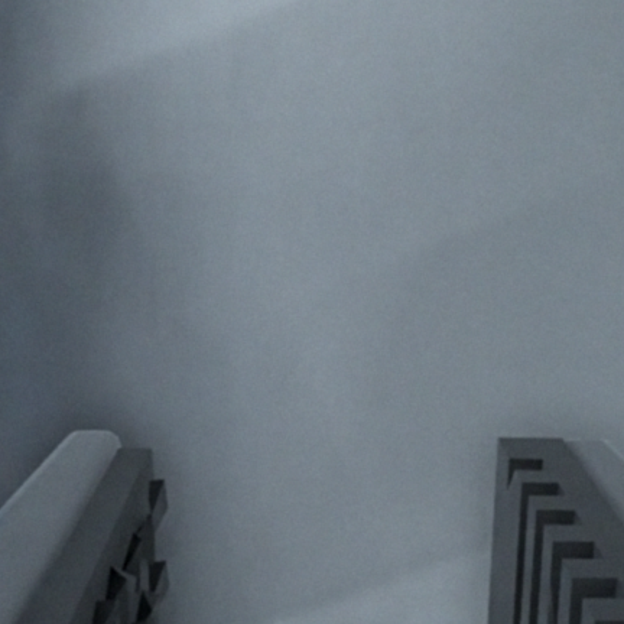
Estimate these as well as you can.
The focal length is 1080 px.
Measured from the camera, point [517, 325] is 9 centimetres away.
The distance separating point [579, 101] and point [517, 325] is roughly 2 centimetres.
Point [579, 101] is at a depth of 9 centimetres.
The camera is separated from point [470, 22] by 10 centimetres.
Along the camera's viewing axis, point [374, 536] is 9 centimetres out.
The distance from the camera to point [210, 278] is 9 centimetres.
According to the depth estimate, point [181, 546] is 9 centimetres from the camera.
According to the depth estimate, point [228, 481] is 9 centimetres from the camera.
